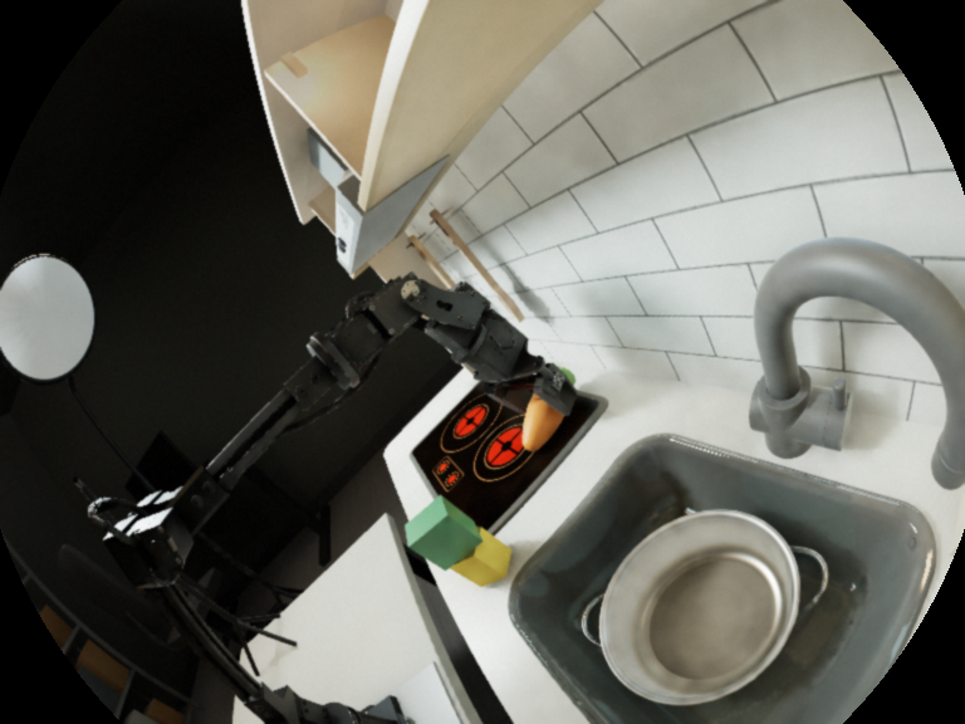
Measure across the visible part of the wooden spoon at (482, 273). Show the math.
Real size ≈ 14.8 cm
Edge pixels: (431, 211), (522, 320)
Size in pixels = √((522 - 431)² + (320 - 211)²) = 142 px
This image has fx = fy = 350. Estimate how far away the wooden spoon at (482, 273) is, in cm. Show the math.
Distance = focal length · real size / size in pixels = 350 · 14.8 / 142 = 36.5 cm
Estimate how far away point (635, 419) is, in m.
0.277
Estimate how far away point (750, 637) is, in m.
0.123
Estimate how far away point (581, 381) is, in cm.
37.7
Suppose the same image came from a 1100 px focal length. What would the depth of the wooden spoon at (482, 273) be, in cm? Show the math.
Distance = focal length · real size / size in pixels = 1100 · 14.8 / 142 = 114.6 cm
